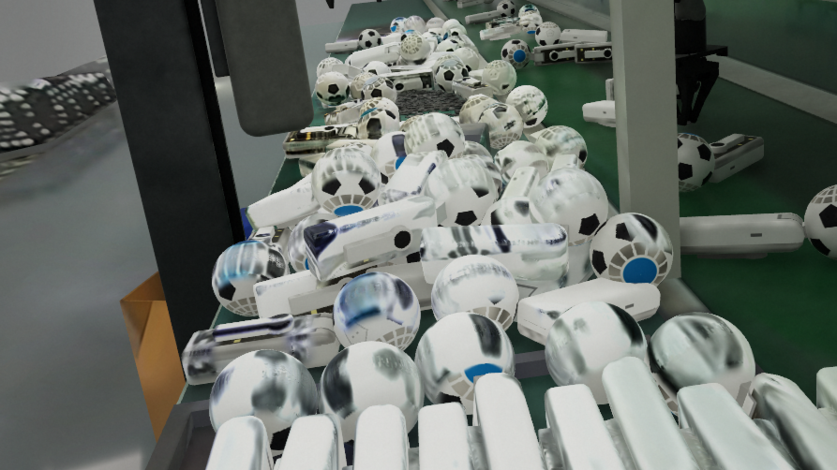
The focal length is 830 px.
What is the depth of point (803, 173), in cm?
91.6
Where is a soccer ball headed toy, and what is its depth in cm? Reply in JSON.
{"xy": [472, 195], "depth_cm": 70.4}
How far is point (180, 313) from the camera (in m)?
1.092
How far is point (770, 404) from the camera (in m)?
0.428
